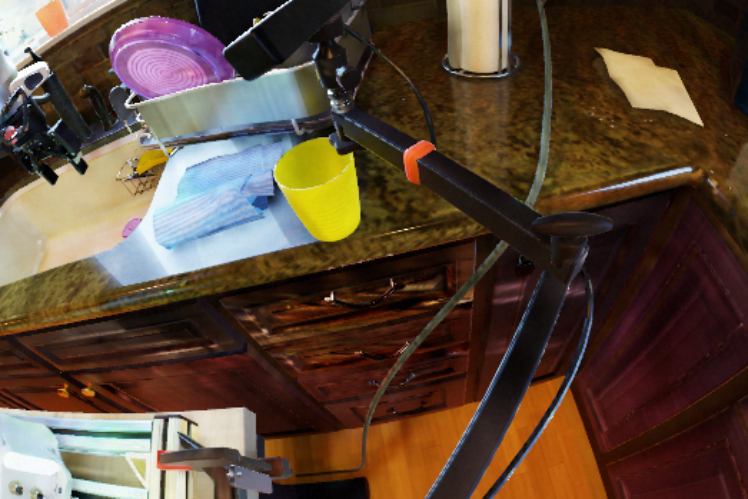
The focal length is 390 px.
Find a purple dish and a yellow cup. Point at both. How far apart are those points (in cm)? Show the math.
Purple dish: at (146, 50), depth ≈ 37.2 cm
Yellow cup: at (301, 168), depth ≈ 38.5 cm
Offset across the image ≈ 25.5 cm
Depth offset = 38.5 − 37.2 = 1.3 cm
Distance = √(offset across the image² + depth offset²) = √(25.5² + 1.3²) = 25.5 cm
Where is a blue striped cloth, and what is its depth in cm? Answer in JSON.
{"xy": [246, 188], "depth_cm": 40.7}
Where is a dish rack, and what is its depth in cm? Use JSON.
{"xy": [303, 106], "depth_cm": 45.7}
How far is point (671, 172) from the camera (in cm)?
38.2
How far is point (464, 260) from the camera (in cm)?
45.9
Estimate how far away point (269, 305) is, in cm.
47.9
